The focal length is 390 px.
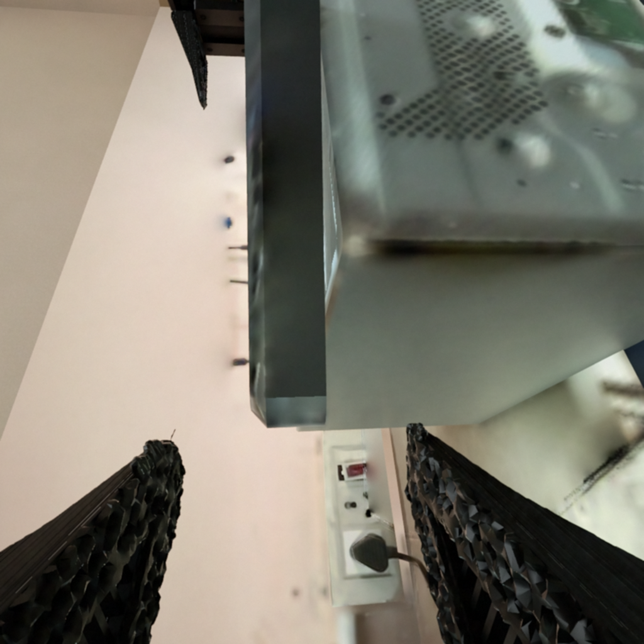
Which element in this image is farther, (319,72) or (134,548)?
(319,72)

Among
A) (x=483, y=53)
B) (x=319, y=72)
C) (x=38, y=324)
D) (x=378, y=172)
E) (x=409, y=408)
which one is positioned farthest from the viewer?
(x=38, y=324)

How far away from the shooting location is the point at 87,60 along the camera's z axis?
1217 millimetres

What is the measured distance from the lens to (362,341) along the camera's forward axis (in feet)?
0.54

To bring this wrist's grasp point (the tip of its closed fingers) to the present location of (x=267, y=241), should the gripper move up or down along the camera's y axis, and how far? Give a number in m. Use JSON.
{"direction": "up", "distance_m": 0.052}

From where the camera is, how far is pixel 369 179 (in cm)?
11.5

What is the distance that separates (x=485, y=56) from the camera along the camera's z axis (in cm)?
15.2

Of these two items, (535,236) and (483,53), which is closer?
(535,236)

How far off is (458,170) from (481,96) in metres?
0.04

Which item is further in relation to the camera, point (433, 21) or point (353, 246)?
point (433, 21)

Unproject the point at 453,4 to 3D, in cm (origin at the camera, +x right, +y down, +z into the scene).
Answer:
(5.8, -13.9, 17.0)

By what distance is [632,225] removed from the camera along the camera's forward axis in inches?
4.57

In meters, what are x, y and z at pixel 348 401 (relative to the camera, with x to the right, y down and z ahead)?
(0.017, 0.051, 0.250)

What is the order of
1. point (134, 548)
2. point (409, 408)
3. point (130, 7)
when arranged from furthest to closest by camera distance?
1. point (130, 7)
2. point (409, 408)
3. point (134, 548)

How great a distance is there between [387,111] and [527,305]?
0.279 ft

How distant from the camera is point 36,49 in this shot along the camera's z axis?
122.4 centimetres

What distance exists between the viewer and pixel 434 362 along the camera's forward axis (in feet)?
0.63

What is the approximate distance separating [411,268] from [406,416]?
0.21 metres

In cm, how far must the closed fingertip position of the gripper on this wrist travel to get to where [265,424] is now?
1.3

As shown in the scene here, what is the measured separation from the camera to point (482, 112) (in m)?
0.14

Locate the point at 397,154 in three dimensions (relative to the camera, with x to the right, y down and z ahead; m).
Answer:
(0.024, -0.053, 0.121)

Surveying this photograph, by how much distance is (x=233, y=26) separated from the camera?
0.40 m

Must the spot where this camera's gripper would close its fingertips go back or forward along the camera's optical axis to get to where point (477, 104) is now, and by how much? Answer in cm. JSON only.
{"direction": "forward", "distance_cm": 3.8}

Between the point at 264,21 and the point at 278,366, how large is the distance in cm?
8.0

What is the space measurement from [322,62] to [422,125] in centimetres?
4.8

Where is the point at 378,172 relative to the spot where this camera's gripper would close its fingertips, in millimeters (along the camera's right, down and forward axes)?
(24, -79, 18)

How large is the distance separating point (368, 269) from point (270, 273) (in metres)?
0.04
